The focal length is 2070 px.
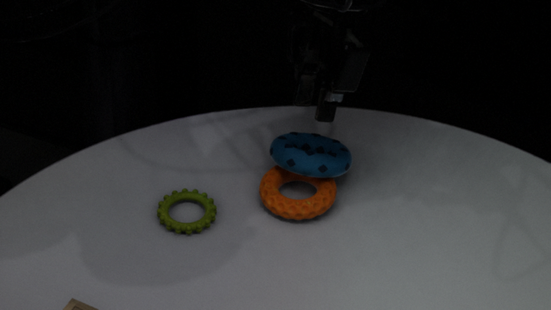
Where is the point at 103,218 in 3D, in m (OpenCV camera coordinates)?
(-0.196, 0.073, 2.353)

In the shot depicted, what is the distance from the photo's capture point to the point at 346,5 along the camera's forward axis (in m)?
2.08

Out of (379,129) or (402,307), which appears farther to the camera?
(379,129)

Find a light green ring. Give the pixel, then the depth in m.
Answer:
(179, 226), 2.328 m

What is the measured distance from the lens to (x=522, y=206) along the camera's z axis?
237.6 centimetres

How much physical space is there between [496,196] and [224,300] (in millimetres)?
355

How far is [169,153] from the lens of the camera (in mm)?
2437

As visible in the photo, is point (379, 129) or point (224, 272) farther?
point (379, 129)

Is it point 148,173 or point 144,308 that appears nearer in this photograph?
point 144,308

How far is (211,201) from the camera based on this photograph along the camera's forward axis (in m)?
2.36

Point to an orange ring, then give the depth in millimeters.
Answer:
(312, 206), 2341 millimeters

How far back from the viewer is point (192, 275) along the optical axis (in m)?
2.29

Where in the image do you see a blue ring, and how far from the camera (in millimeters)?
[292,148], 2361 millimeters

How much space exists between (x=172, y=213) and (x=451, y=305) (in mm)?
340

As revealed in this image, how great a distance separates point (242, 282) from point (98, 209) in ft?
0.66

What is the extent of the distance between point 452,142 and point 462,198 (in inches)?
3.87

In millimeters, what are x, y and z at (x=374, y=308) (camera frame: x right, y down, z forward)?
(108, 167, 2253)

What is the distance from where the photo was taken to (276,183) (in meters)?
2.37

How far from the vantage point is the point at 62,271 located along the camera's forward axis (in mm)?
2289

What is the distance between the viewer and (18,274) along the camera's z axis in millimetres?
2285
